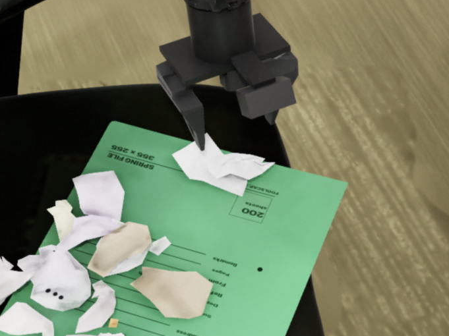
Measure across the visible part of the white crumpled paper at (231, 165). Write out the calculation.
True span: about 6.2 cm
Opposite edges: (207, 164), (268, 167)
Span in the image = sqrt((268 - 207)^2 + (167 - 164)^2) = 61 px
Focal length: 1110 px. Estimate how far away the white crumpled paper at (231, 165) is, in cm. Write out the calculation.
Depth = focal length * true span / span in the image = 1110 * 6.2 / 61 = 112.8 cm
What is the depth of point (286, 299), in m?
1.018
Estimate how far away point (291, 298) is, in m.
1.018
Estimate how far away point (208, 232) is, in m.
1.073
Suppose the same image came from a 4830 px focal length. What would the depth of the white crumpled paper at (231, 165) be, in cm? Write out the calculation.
Depth = focal length * true span / span in the image = 4830 * 6.2 / 61 = 490.9 cm
